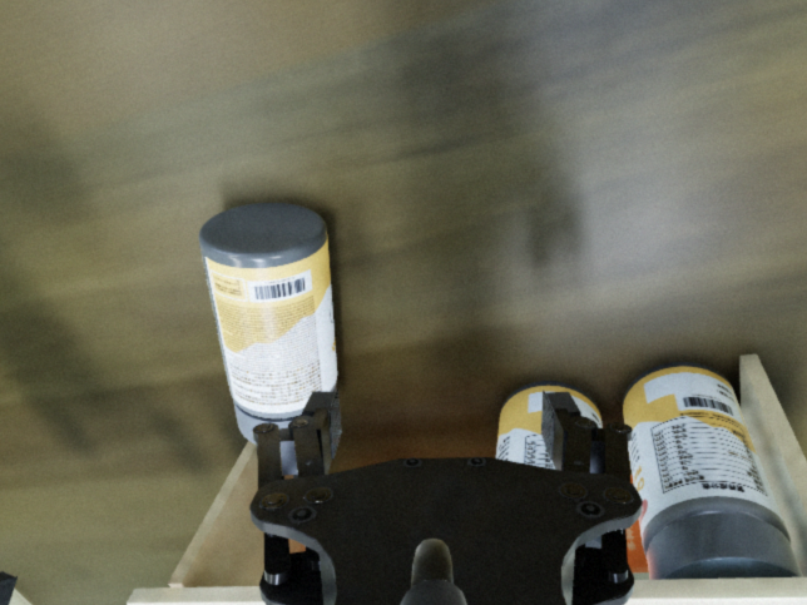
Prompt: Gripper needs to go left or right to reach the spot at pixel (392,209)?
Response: left

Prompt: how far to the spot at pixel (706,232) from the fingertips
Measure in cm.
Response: roughly 13.7 centimetres

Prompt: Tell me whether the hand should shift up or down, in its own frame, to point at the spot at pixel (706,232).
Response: Go up.

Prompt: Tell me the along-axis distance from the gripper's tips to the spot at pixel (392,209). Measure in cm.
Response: I'd say 8.1 centimetres.

